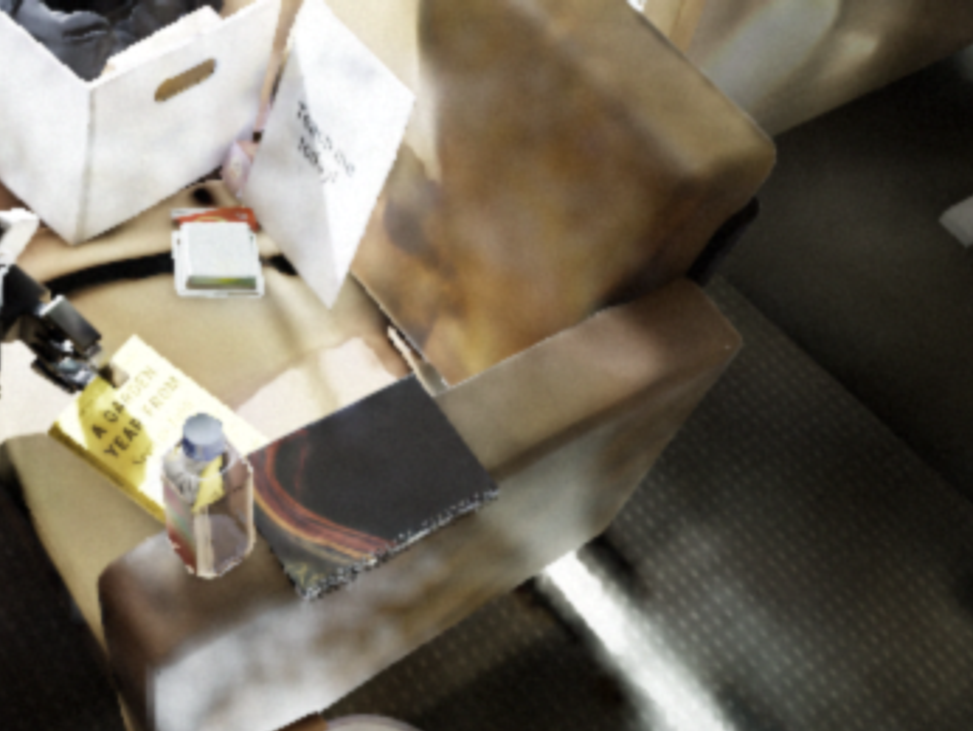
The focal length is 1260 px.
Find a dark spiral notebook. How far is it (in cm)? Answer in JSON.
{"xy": [313, 482], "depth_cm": 116.1}
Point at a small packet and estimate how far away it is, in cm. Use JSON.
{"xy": [217, 268], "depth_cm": 153.9}
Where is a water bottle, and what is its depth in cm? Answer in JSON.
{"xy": [209, 499], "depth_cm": 98.9}
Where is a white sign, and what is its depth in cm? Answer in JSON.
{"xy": [352, 156], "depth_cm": 151.3}
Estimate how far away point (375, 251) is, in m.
1.556
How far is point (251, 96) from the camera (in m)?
1.654
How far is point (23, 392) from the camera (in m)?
1.430
